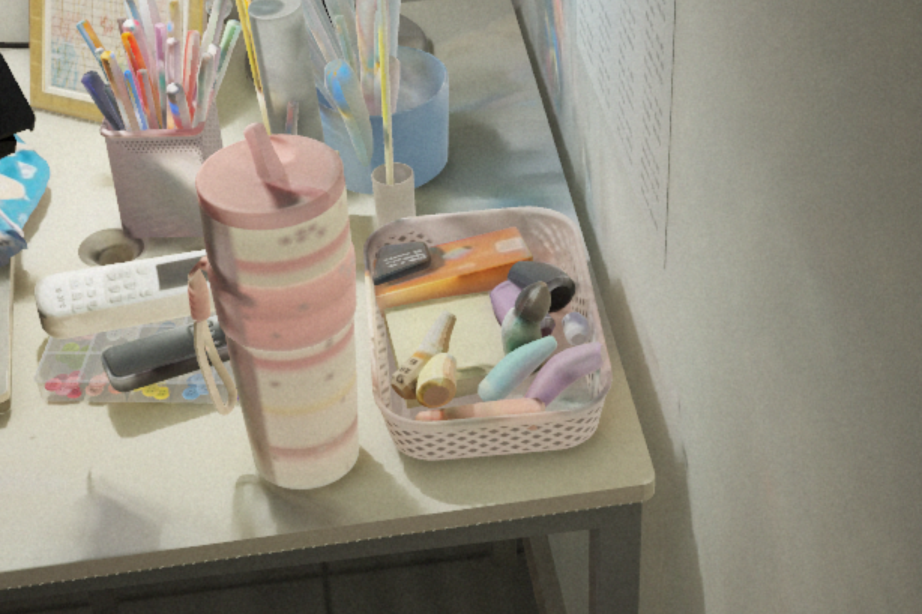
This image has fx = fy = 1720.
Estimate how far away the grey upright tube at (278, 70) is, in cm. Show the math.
Actual size: about 3.8 cm
Endpoints: (259, 74), (312, 66)
Size in pixels = sqrt((312 - 259)^2 + (74 - 66)^2) = 54 px
Depth = focal length * actual size / size in pixels = 1720 * 3.8 / 54 = 121.0 cm
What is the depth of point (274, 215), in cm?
96.4
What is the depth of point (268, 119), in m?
1.292
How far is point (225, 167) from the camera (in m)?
1.005
